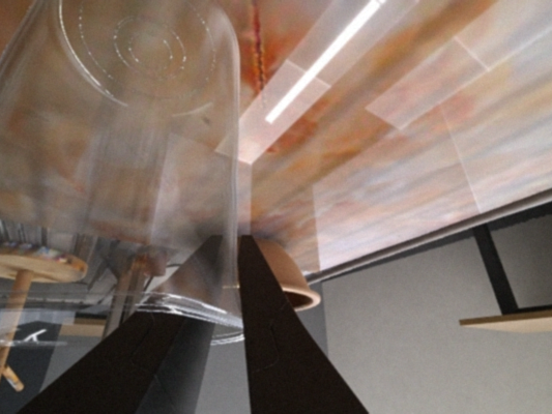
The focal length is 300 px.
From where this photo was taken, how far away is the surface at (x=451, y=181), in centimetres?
27
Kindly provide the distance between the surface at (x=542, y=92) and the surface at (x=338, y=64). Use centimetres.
13
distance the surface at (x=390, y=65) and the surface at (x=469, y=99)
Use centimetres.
6
